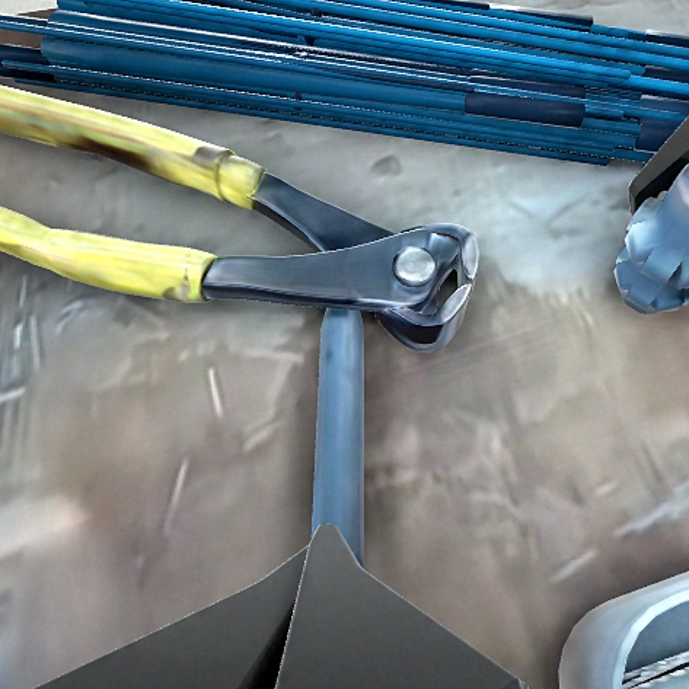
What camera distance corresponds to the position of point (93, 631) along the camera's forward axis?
147mm

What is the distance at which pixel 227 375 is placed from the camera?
0.561 ft

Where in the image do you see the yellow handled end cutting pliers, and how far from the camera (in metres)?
(407, 293), 0.162 metres

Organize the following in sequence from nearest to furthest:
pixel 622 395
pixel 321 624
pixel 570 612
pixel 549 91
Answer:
1. pixel 321 624
2. pixel 570 612
3. pixel 622 395
4. pixel 549 91

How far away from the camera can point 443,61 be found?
19.6cm

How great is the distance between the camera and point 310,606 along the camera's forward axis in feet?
0.237

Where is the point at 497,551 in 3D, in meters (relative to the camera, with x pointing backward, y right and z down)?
(-0.149, 0.033, 0.045)

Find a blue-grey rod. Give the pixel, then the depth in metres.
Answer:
[329, 456], 0.149 metres

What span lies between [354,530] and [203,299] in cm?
6.7

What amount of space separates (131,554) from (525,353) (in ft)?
0.332

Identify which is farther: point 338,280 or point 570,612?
point 338,280

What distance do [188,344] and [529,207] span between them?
97 mm

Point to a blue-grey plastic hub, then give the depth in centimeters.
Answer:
(667, 238), 14.6 centimeters

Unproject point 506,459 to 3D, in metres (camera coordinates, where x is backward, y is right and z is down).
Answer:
(-0.158, 0.037, 0.026)

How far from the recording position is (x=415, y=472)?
0.158 m

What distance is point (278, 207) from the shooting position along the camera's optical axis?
0.181 meters

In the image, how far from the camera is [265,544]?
15.3 centimetres

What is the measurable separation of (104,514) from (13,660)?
0.032 metres

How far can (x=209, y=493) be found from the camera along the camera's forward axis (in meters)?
0.159

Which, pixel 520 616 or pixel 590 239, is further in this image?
pixel 590 239
